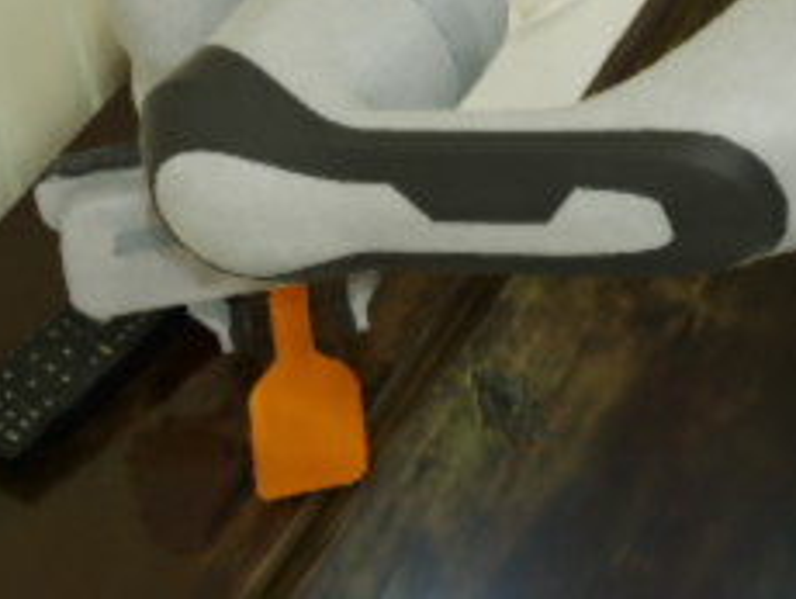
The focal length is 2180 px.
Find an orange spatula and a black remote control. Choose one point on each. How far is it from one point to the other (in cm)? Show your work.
Orange spatula: at (288, 441), depth ≈ 103.8 cm
Black remote control: at (8, 399), depth ≈ 107.9 cm
Gap across the image ≈ 13.8 cm
Depth gap = 107.9 - 103.8 = 4.1 cm
Straight-line distance = √(gap across the image² + depth gap²) = √(13.8² + 4.1²) = 14.4 cm
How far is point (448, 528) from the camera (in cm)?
103.5
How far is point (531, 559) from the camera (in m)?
1.050
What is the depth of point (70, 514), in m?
1.043
